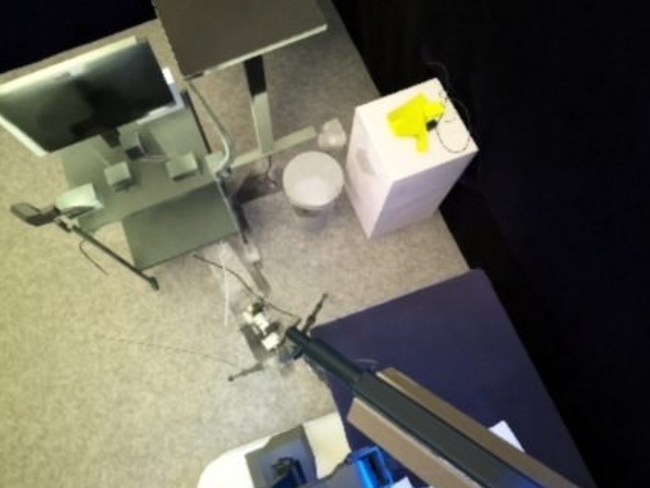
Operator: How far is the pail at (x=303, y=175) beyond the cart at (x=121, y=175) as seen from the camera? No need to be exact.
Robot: ~0.5 m
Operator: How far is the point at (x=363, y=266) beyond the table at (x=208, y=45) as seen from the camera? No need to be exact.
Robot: ~0.7 m
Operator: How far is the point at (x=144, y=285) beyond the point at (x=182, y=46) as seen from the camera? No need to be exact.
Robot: ~0.6 m
